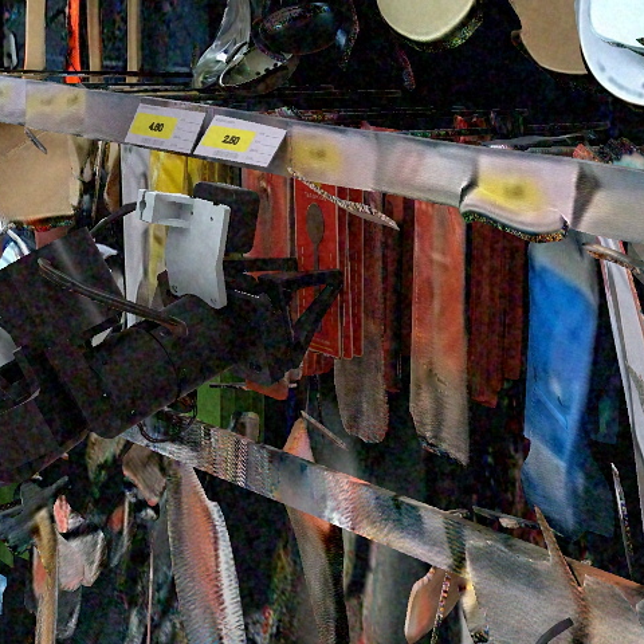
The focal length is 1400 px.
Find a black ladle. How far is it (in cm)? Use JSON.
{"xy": [309, 22], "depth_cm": 93.7}
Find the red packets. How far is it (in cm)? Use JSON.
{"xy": [452, 289], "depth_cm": 97.8}
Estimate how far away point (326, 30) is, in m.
0.948
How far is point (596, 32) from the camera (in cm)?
82.5
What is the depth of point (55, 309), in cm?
86.3
